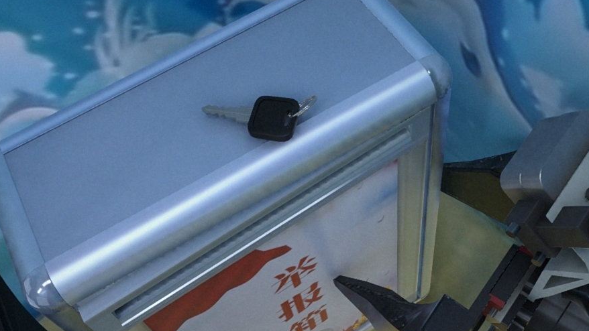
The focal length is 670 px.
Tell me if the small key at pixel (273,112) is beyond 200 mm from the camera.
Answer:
yes
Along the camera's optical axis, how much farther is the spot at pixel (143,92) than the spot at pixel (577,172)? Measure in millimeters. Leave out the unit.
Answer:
60
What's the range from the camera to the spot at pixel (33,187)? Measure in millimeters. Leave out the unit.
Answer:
298
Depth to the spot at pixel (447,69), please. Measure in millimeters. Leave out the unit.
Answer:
310
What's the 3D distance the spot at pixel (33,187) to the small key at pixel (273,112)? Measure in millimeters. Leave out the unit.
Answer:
113
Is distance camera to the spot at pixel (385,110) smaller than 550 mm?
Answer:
yes
